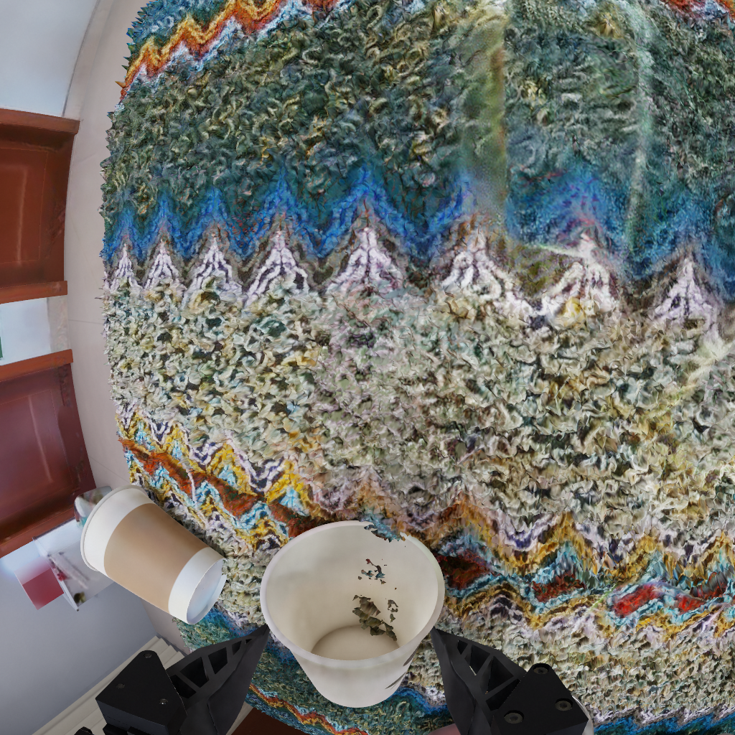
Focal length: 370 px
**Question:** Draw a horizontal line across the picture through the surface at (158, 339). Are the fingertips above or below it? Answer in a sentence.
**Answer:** The fingertips appear below the surface at (158, 339) in the picture.

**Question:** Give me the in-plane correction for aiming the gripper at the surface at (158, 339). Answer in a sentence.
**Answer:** The horizontal and vertical correction to target the surface at (158, 339) is 11.4 cm to the left and 14.1 cm up.

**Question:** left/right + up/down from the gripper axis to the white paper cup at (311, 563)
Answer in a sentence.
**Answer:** The sideways and vertical offset from the gripper's axis to the white paper cup at (311, 563) is 1.8 cm to the left and 2.8 cm up.

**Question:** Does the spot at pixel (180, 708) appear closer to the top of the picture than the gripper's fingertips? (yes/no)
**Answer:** No.

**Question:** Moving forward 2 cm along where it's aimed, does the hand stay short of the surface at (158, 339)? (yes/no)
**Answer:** Yes.

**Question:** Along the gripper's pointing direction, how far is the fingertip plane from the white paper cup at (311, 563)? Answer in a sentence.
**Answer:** The forward offset of the white paper cup at (311, 563) from the gripper's fingertips along the approach axis is 1.5 cm.

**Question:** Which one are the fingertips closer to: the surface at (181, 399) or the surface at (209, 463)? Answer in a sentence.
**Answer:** Among the surface at (181, 399) and the surface at (209, 463), the end effector's fingertips are closer to the surface at (209, 463).

